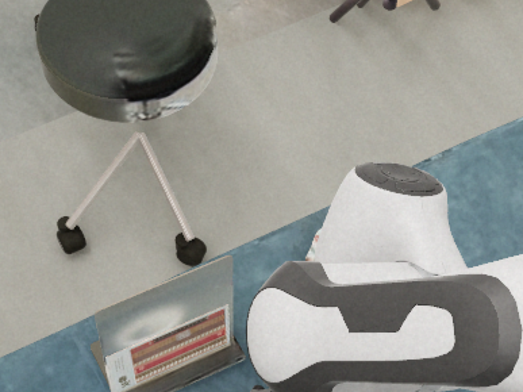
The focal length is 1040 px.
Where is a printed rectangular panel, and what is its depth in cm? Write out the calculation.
Location: (126, 365)
Endpoints: (108, 376), (229, 323)
Span in the image = sqrt((229 - 108)^2 + (376 - 323)^2) = 132 px
True span: about 14.0 cm
Distance from the camera = focal length * true span / span in the image = 1040 * 14.0 / 132 = 110.3 cm
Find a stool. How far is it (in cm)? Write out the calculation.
Location: (125, 37)
Endpoints: (36, 43), (217, 43)
Span in the image = 217 - 36 = 181 px
True span: about 29.4 cm
Distance from the camera = focal length * true span / span in the image = 1040 * 29.4 / 181 = 168.9 cm
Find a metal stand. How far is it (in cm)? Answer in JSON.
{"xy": [145, 314], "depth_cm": 102.7}
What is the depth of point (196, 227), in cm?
210.9
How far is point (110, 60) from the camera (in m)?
1.703
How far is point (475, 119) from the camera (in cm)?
232.3
